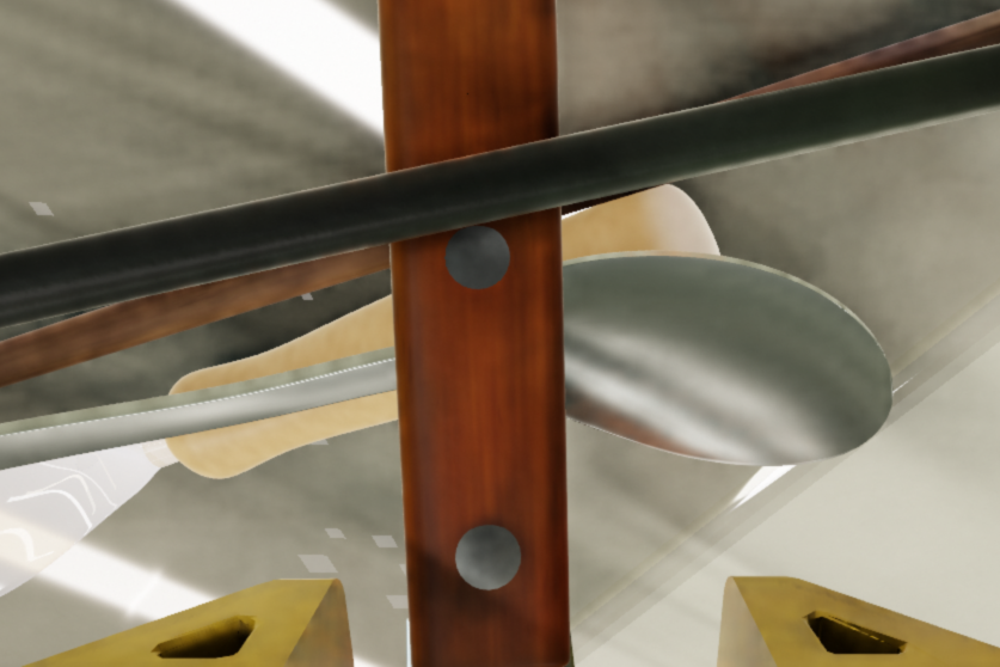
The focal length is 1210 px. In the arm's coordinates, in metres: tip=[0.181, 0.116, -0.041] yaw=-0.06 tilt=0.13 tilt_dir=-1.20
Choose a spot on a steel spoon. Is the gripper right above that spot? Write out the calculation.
Steel spoon: pixel (639, 377)
Where the gripper would land: (529, 527)
Offset right in the image ≈ 0.015 m
Offset up in the image ≈ -0.021 m (measured parallel to the ground, though from here the point appears above the landing spot)
Image right, in the arm's axes = (cos(yaw), sin(yaw)) = (cos(-0.06), sin(-0.06)) = (0.998, -0.060)
Image up, in the arm's axes = (-sin(yaw), cos(yaw)) = (0.060, 0.998)
Move = offset right · image right + offset up · image up = 0.015 · (0.998, -0.060) + (-0.021) · (0.060, 0.998) = (0.014, -0.022) m
New position = tip + move = (0.181, 0.116) + (0.014, -0.022) = (0.195, 0.094) m
Distance to move = √(0.014² + (-0.022)²) = 0.026 m
Lined up (within 0.02 m)? 0.026 ≥ 0.02, so no
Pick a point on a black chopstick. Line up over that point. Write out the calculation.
Black chopstick: pixel (459, 193)
Where the gripper would land: (529, 527)
Offset right in the image ≈ -0.005 m
Offset up in the image ≈ 0.027 m
Image right, in the arm's axes = (cos(yaw), sin(yaw)) = (cos(-0.06), sin(-0.06)) = (0.998, -0.060)
Image up, in the arm's axes = (-sin(yaw), cos(yaw)) = (0.060, 0.998)
Move = offset right · image right + offset up · image up = -0.005 · (0.998, -0.060) + 0.027 · (0.060, 0.998) = (-0.003, 0.027) m
New position = tip + move = (0.181, 0.116) + (-0.003, 0.027) = (0.178, 0.143) m
Distance to move = √((-0.003)² + 0.027²) = 0.027 m
Already lined up (within 0.02 m)? 0.027 ≥ 0.02, so no
